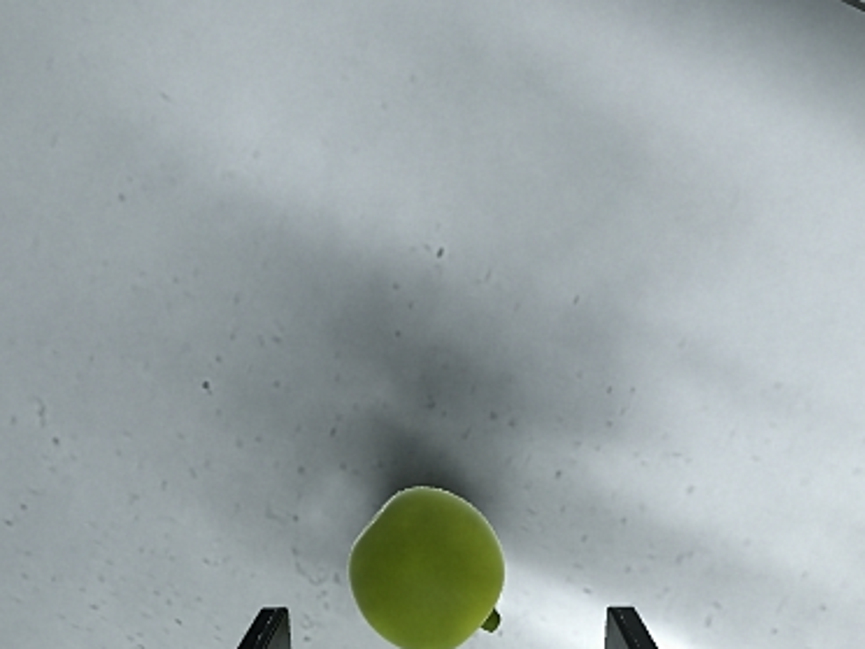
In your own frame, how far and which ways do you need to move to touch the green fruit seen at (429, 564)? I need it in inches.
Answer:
Left 0.3 inches; up 0.0 inches; forward 0.8 inches
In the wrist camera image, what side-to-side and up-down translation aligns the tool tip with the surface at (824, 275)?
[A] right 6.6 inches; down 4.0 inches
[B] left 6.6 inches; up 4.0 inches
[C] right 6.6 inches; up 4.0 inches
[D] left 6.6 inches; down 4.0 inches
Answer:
[C]
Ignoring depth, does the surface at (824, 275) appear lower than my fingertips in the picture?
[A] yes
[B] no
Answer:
[B]
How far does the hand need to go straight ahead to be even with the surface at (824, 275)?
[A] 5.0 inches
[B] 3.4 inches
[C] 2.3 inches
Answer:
[B]
